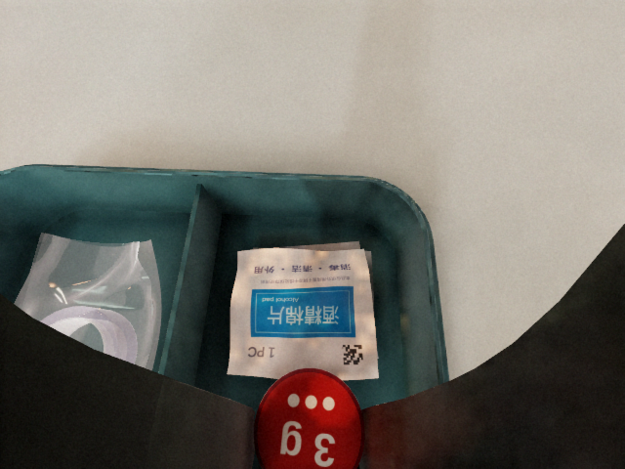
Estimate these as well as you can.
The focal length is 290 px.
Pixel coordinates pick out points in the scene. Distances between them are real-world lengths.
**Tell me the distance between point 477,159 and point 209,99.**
136mm

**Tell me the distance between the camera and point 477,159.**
139mm

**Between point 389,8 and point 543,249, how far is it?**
161mm

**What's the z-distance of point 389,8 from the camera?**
177mm

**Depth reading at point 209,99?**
151mm

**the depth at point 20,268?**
114mm

